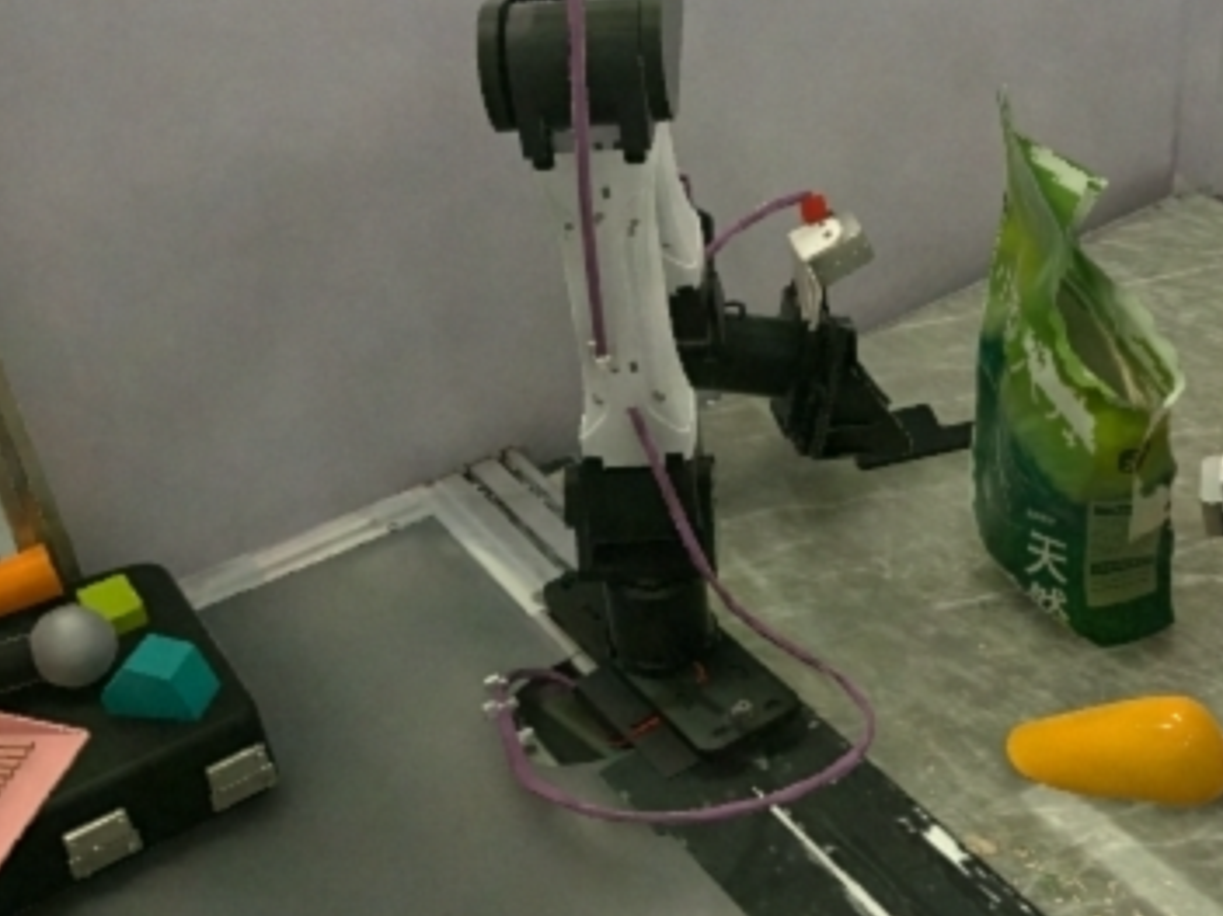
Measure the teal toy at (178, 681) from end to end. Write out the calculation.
Physical span ~ 5.6 cm
Edges: (119, 671), (218, 688)
Apparent span = sqrt((218 - 119)**2 + (688 - 671)**2) = 100 px
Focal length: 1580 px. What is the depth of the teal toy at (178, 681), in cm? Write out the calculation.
Depth = focal length * physical span / apparent span = 1580 * 5.6 / 100 = 88.5 cm
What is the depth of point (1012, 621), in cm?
100.4
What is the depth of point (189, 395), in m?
1.061
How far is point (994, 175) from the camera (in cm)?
140.3
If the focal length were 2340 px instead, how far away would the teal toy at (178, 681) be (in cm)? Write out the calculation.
Depth = focal length * physical span / apparent span = 2340 * 5.6 / 100 = 131.0 cm
